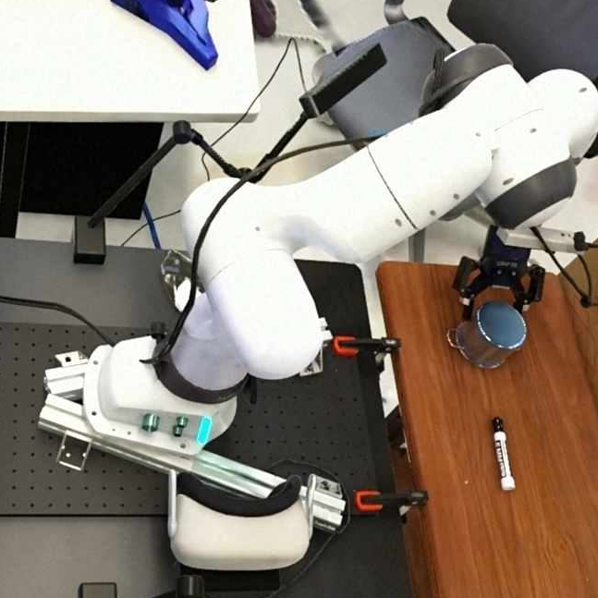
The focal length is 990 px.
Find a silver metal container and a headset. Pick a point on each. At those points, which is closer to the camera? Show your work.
Silver metal container: at (488, 336), depth ≈ 160.4 cm
Headset: at (250, 537), depth ≈ 127.5 cm
Compare the depths: 127.5 < 160.4
Closer: headset
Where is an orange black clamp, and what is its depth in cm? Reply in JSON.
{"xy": [349, 345], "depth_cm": 161.7}
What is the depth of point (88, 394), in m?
1.408
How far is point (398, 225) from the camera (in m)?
1.072
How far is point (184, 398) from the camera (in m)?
1.327
